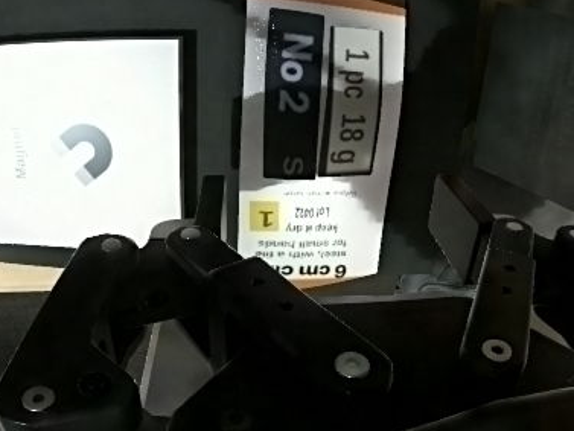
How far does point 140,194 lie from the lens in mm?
178

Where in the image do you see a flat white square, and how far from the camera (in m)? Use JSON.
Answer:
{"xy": [23, 168], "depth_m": 0.169}

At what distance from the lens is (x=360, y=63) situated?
16.5cm

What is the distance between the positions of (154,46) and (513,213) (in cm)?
17.2

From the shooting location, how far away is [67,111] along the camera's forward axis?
0.531ft

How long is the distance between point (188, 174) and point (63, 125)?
0.052 metres

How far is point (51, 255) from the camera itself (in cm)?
20.2

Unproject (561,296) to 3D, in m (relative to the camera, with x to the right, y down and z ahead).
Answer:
(0.077, 0.025, 0.123)

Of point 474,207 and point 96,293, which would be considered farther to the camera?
point 474,207

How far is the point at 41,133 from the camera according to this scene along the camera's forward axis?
0.164 meters

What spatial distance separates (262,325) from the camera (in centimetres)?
8.4

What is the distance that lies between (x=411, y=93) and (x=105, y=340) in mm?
143

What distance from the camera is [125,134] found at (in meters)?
0.168

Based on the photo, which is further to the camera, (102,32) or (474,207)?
(102,32)

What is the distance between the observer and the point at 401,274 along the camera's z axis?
22.1 cm

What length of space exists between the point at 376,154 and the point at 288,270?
0.061m

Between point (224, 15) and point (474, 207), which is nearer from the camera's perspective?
point (474, 207)

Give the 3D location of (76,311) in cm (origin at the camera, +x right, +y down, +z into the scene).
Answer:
(-4.0, 1.9, 8.8)
